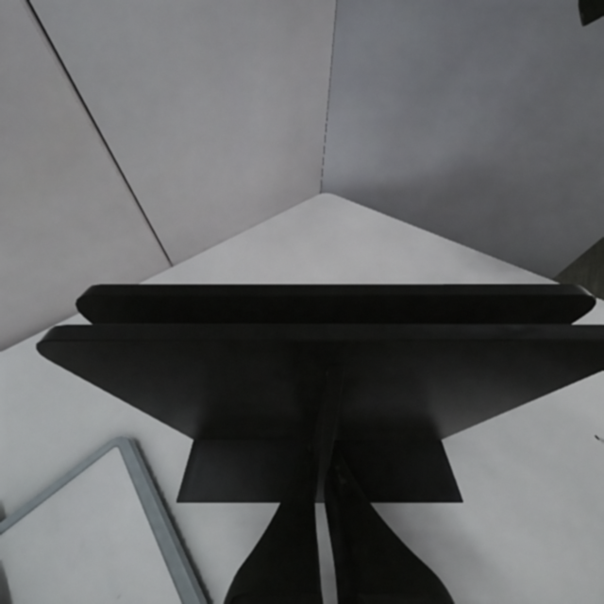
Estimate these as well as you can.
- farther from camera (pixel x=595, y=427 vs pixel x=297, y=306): pixel x=595, y=427
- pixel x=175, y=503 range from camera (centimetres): 18.0
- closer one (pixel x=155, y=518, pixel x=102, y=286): pixel x=102, y=286
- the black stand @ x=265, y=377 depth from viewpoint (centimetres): 6.9
